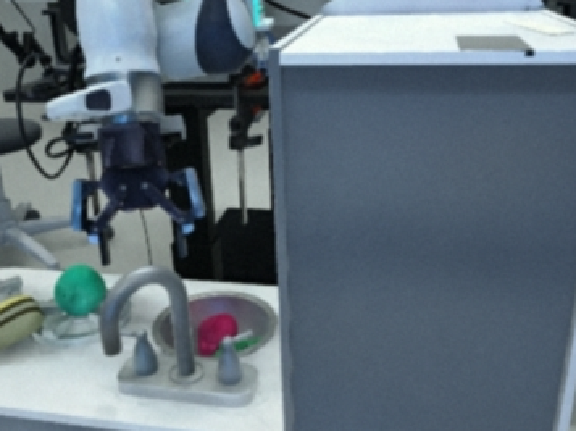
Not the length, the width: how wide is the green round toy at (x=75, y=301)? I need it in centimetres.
6.2
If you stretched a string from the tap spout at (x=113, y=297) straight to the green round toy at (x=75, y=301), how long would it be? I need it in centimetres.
22.4
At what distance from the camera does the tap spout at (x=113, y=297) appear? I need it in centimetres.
58.0
